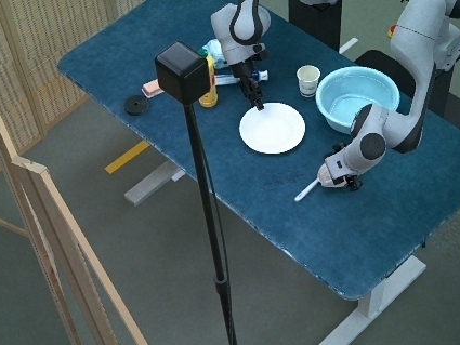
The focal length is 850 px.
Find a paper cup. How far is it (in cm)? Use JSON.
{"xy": [305, 75], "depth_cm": 280.6}
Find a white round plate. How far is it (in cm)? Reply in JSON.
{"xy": [270, 134], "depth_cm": 272.5}
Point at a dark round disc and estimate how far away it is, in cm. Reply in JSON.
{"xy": [131, 106], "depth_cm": 284.0}
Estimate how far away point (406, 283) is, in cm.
317.0
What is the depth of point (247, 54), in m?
2.68
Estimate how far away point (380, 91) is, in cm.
274.2
